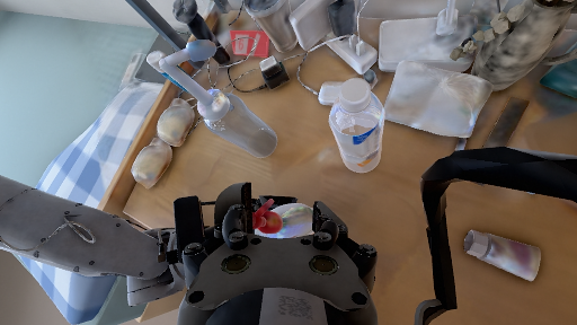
**Question:** If I'm looking through this camera, how far away is the grey-brown rectangular strip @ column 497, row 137?
**Answer:** approx. 347 mm

**Question:** What is the lateral distance, with direction, from the gripper tips to the white tissue pack @ column 418, row 102?
**Answer:** right: 198 mm

**Question:** What's the left-right, up-down, front-back correction to get the jaws on the clear bottle @ column 362, row 130?
**Answer:** right: 81 mm, then up: 62 mm, then forward: 53 mm

**Question:** For the grey-brown rectangular strip, what's the left/right correction for the gripper?
**Answer:** right: 314 mm

**Question:** How far sideways must you move the gripper to be aligned with the point at column 218, row 164?
**Answer:** left: 145 mm

